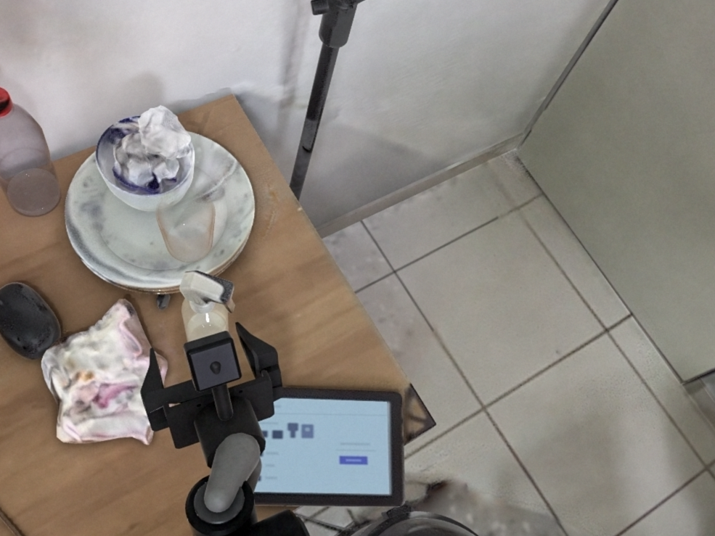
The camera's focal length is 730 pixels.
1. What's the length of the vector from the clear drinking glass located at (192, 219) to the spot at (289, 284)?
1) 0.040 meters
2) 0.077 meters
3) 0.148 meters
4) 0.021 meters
3)
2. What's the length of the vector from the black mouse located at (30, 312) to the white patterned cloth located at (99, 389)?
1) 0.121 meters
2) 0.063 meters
1)
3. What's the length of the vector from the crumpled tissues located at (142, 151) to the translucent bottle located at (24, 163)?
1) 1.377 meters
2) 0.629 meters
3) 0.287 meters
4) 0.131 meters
4)
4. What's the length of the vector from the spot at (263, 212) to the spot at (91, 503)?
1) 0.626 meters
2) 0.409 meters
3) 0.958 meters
2)
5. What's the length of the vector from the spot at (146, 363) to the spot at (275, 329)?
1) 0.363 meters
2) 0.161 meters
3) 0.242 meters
2)
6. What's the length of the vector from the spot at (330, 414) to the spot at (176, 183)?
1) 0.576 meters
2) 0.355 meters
2)
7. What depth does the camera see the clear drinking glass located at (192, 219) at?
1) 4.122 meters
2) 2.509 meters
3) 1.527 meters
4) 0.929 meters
4)
